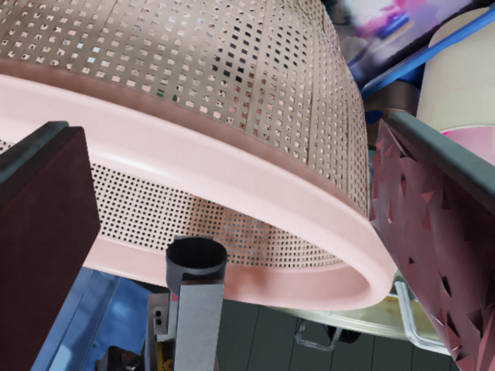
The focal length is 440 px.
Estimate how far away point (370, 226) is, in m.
0.216
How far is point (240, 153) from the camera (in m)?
0.170
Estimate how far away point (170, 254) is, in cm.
24.5
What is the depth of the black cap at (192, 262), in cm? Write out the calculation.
True size ≈ 3.5 cm
Edges: (166, 271), (227, 251)
Size in pixels = √((227 − 166)² + (271 − 251)²) = 64 px
Depth = focal length × true size ÷ size in pixels = 440 × 3.5 ÷ 64 = 24.1 cm
